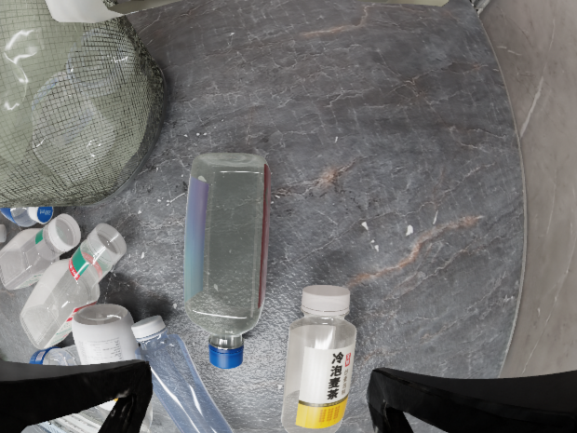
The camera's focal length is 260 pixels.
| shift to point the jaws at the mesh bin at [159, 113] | left 0.111 metres, then up 0.166 metres |
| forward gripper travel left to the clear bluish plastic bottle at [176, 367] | 0.126 metres |
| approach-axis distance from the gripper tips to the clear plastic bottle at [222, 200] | 0.105 metres |
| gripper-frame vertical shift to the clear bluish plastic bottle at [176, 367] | down 0.079 metres |
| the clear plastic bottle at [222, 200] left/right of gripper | left |
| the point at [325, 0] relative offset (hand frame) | right 0.074 metres, then up 0.333 metres, then forward 0.164 metres |
